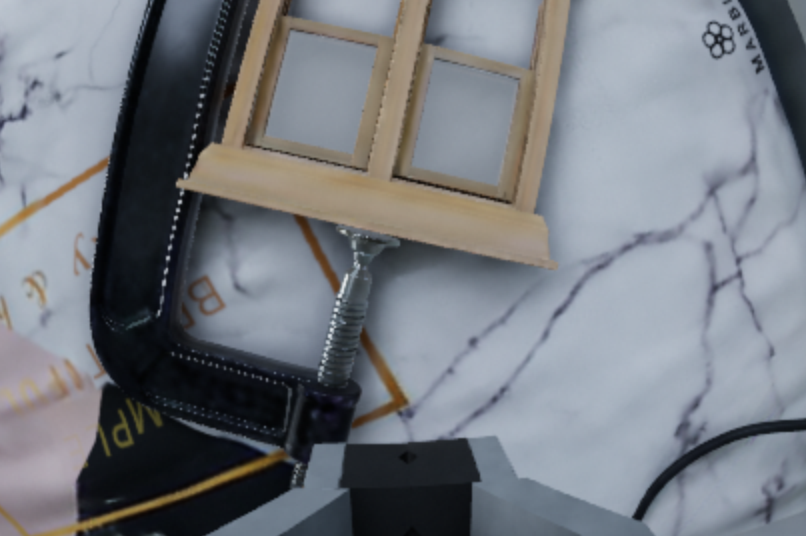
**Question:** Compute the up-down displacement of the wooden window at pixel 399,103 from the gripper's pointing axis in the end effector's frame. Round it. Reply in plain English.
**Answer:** 3 inches up in the wrist view.

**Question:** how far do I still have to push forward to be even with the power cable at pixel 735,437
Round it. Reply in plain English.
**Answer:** Approximately 6 inches.

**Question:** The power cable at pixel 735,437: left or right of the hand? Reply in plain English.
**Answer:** Right, judging by the image.

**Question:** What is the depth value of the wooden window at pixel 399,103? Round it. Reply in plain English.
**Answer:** It's roughly 9 inches from the lens.

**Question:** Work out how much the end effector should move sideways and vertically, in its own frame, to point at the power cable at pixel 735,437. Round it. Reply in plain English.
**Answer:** Go 7 inches right and 3 inches down.

